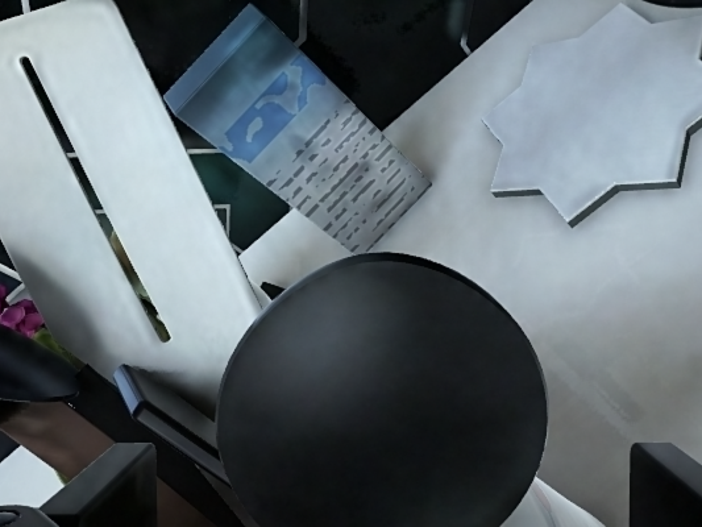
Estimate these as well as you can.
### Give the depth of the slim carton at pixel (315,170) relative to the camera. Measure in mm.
approximately 446 millimetres

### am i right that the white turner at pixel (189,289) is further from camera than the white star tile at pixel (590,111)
no

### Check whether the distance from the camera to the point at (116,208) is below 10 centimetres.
no

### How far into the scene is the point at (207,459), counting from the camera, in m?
approximately 0.221 metres

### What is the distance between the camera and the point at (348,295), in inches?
approximately 5.0 inches

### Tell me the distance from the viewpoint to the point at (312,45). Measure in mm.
approximately 489 millimetres

